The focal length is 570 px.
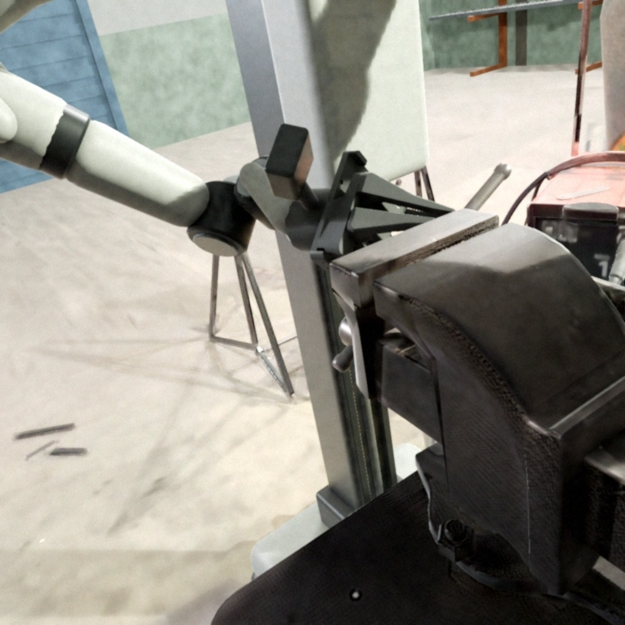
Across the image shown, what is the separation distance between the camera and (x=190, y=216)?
545mm

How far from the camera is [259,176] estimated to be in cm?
51.4

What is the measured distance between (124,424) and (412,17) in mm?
1684

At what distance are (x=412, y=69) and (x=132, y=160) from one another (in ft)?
1.17

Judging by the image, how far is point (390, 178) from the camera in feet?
2.32

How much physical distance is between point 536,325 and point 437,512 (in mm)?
137

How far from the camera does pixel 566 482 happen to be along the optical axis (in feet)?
0.82

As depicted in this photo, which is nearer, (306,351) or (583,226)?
(306,351)

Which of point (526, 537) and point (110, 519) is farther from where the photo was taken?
point (110, 519)

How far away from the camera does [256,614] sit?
0.32 m

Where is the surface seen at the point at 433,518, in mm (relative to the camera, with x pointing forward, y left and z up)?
(340, -73, -124)

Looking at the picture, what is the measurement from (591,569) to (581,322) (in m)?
0.13

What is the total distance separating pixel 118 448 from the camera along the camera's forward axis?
6.067 feet

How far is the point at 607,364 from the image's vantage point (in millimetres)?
279

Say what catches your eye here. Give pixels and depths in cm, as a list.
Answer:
- bench vise (541,405): 25.9 cm

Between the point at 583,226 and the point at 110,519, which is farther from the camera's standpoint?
the point at 110,519

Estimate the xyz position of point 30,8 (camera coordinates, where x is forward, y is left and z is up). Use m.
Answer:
(0.443, 0.221, 0.237)

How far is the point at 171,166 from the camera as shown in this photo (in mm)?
534
